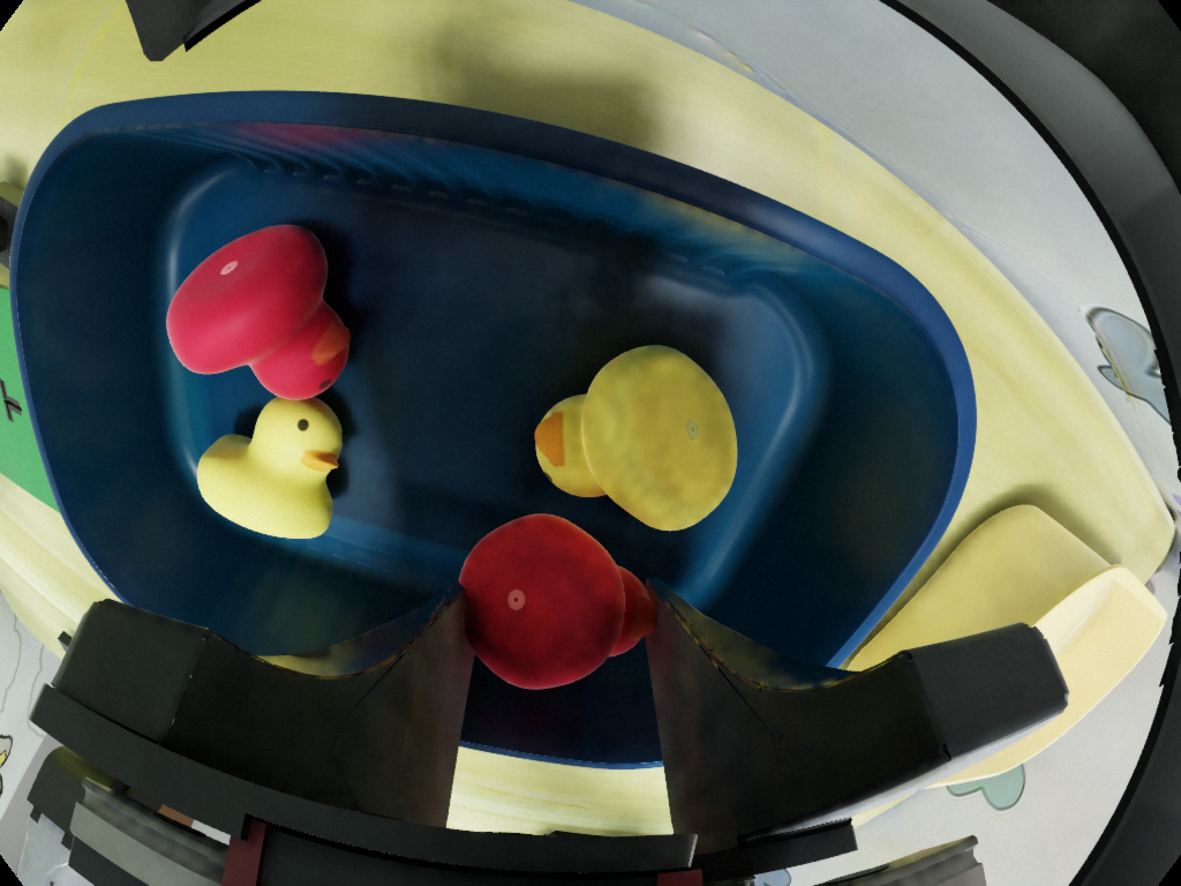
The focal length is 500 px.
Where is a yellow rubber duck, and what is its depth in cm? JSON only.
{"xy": [642, 425], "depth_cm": 10.1}
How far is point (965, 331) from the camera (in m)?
0.128
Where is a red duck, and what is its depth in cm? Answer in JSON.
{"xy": [563, 599], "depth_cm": 10.8}
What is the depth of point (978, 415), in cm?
14.3
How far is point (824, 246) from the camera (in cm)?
6.4
